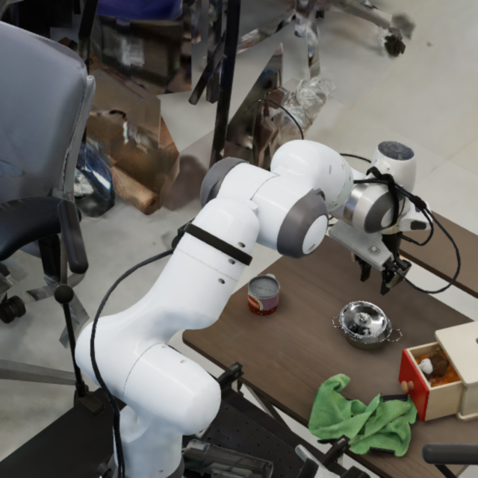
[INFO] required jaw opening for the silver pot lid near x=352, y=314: 0.10 m
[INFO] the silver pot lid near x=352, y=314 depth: 2.90 m
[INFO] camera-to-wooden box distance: 2.74 m
